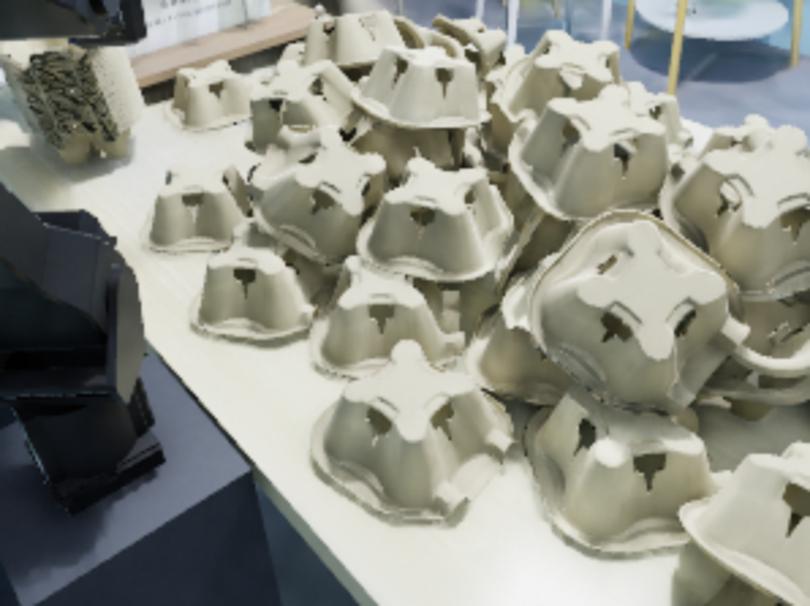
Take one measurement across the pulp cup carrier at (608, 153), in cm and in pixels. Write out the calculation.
Physical size: about 9.9 cm
Edge pixels: (519, 176), (668, 139)
Size in the image = sqrt((668 - 519)^2 + (176 - 139)^2) = 154 px
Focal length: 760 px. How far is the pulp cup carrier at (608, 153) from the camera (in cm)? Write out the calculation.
Depth = focal length * physical size / size in the image = 760 * 9.9 / 154 = 48.9 cm
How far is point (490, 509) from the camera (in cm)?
44.0
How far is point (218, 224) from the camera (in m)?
0.664
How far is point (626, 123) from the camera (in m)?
0.497
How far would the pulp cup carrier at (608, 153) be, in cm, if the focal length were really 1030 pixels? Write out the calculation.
Depth = focal length * physical size / size in the image = 1030 * 9.9 / 154 = 66.2 cm
